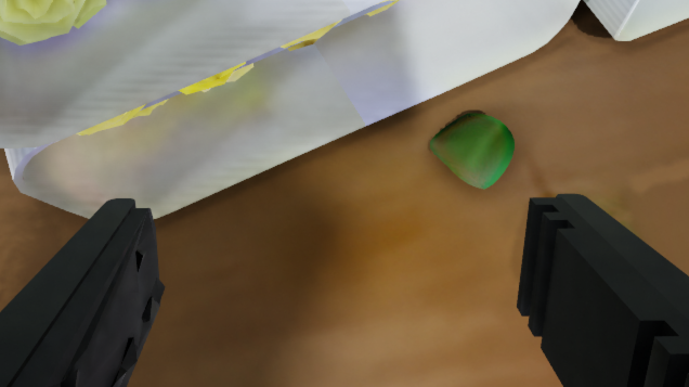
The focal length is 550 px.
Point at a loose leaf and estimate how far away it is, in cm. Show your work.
Position in the image: (475, 163)
Edges: (451, 122), (503, 172)
Apparent size = √((503 - 451)² + (172 - 122)²) = 72 px
Physical size ≈ 2.7 cm
Distance from the camera = focal length · physical size / apparent size = 550 · 2.7 / 72 = 20.6 cm
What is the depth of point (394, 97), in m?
0.221
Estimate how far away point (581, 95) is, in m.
0.223
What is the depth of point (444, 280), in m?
0.195
